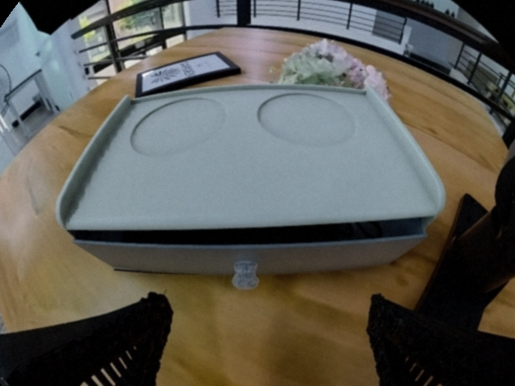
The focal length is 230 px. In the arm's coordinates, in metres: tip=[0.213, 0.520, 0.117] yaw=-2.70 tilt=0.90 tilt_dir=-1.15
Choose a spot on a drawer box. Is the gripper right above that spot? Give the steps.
Drawer box: pixel (229, 132)
Where the gripper would land: (267, 325)
Gap right in the picture: about -0.029 m
Gap up in the picture: about 0.111 m
Picture right, in the arm's axes = (cos(yaw), sin(yaw)) = (cos(-2.70), sin(-2.70)) = (-0.904, -0.427)
Picture up, in the arm's axes = (-sin(yaw), cos(yaw)) = (0.427, -0.904)
Move = gap right * picture right + gap up * picture up = -0.029 * (-0.904, -0.427) + 0.111 * (0.427, -0.904) = (0.074, -0.088) m
Goal = tip + move = (0.213, 0.520) + (0.074, -0.088) = (0.287, 0.432) m
Distance to move = sqrt(0.074^2 + (-0.088)^2) = 0.115 m
Lined up (within 0.02 m)? 0.115 >= 0.02, so no
